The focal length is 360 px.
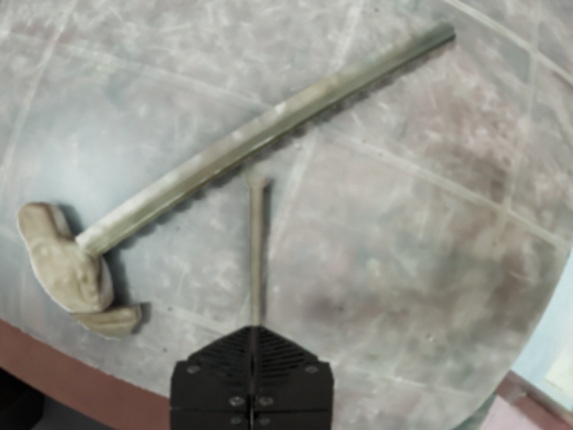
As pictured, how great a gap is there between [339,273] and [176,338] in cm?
12.4

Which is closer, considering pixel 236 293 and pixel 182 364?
pixel 182 364

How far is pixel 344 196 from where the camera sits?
9.56 inches

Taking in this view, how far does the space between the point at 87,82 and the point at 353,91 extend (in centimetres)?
19.1

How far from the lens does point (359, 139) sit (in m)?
0.242

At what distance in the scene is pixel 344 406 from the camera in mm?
251

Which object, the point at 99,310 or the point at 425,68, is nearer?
the point at 99,310

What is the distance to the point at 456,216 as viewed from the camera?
251mm

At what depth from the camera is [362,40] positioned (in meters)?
0.239

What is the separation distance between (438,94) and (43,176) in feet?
0.992

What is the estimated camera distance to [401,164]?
0.804 ft

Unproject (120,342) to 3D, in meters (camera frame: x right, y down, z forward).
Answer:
(-0.121, 0.096, 0.235)

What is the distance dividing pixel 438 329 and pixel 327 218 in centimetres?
12.6

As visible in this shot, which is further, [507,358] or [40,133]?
[507,358]

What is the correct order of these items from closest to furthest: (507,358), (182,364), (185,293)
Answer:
(182,364) < (185,293) < (507,358)

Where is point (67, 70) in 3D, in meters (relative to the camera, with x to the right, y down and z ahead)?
(-0.165, -0.110, 0.222)

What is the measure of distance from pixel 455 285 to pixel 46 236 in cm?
29.6

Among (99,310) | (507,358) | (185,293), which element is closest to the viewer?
(99,310)

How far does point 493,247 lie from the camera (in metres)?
0.255

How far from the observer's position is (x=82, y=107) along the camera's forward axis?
0.225 meters

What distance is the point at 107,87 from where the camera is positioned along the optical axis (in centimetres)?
22.5

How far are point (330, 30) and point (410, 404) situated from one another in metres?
0.297

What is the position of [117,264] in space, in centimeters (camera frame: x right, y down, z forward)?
(-11.8, 3.5, 23.3)
